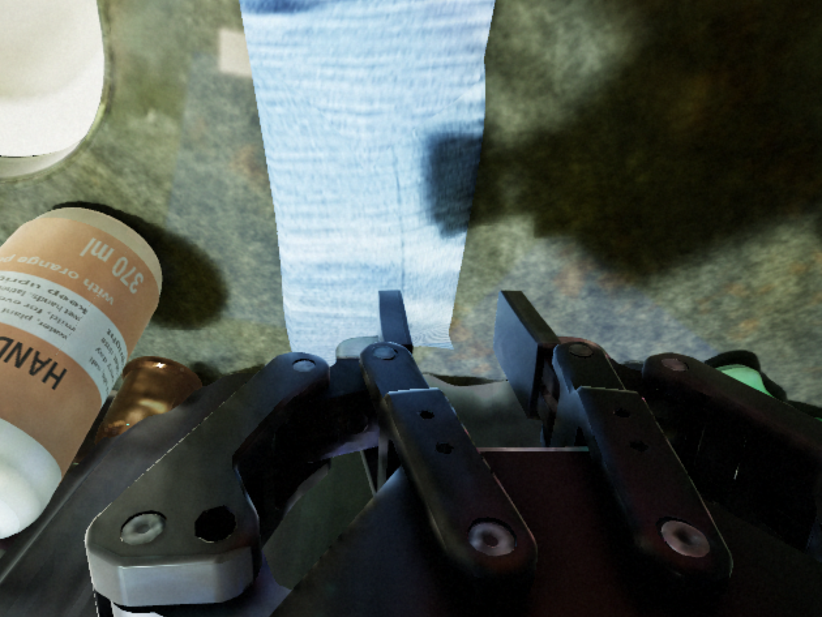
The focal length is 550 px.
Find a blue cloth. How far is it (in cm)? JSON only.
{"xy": [321, 75], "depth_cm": 18.5}
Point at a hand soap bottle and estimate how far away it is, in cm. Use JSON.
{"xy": [1, 408], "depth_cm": 16.9}
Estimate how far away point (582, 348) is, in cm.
12.6
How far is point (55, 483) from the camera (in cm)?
18.7
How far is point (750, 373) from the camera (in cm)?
25.7
